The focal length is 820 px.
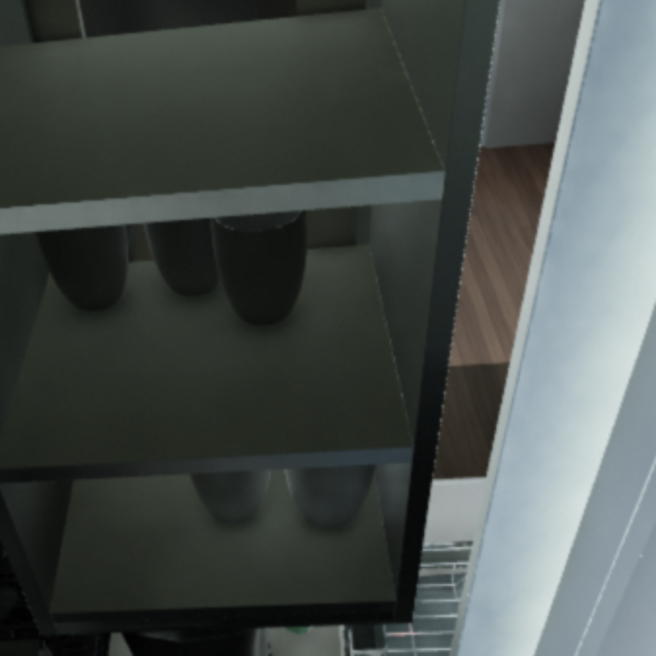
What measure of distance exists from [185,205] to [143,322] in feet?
0.974

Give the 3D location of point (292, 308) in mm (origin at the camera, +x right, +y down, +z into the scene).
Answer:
(-34, -17, 784)

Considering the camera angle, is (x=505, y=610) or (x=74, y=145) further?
(x=505, y=610)

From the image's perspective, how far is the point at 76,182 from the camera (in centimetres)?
52.3

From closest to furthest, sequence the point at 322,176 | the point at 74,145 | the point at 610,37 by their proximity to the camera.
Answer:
1. the point at 610,37
2. the point at 322,176
3. the point at 74,145

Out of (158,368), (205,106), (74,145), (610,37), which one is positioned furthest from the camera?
(158,368)

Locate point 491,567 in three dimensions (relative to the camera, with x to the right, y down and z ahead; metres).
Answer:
(0.145, 0.213, 0.730)

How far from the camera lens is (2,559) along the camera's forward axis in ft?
4.630

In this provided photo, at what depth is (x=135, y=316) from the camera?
0.794 m

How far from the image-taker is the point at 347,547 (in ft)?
2.667

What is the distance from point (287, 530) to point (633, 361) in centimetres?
38.1

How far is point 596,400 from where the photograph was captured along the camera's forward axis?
24.57 inches

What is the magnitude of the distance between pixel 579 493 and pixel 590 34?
35.2 centimetres

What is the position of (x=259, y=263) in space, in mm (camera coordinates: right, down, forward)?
(-60, -53, 721)

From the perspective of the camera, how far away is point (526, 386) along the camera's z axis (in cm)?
61.1

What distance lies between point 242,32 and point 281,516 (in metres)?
0.454

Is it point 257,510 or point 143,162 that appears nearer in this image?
point 143,162

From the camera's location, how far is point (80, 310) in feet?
2.638

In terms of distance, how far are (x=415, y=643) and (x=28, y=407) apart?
82.6 centimetres

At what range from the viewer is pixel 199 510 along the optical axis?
33.51 inches

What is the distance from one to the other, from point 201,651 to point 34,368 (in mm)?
442

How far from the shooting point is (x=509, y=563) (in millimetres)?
728

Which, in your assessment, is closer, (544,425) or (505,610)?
(544,425)
